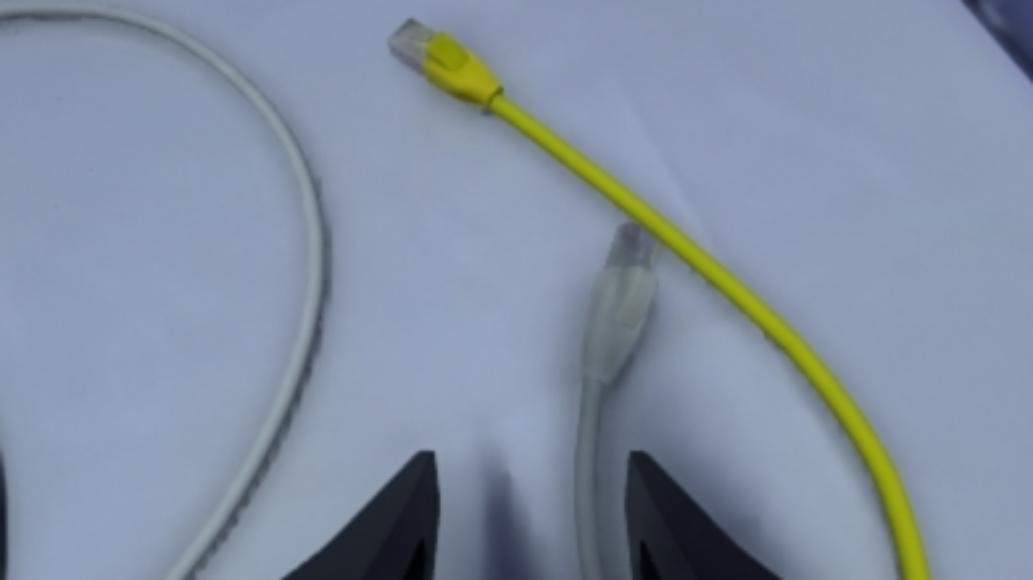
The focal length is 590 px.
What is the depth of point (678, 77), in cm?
18.6
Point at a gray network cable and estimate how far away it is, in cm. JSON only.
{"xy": [586, 547], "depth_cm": 13.5}
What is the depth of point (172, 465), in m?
0.152
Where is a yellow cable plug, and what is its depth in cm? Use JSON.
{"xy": [438, 51], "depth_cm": 17.3}
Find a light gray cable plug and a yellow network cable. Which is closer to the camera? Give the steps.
Light gray cable plug: pixel (612, 301), depth: about 14.7 cm
Yellow network cable: pixel (507, 112), depth: about 17.7 cm
Comparison: 14.7 < 17.7
Closer to the camera: light gray cable plug
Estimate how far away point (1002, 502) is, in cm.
14.5
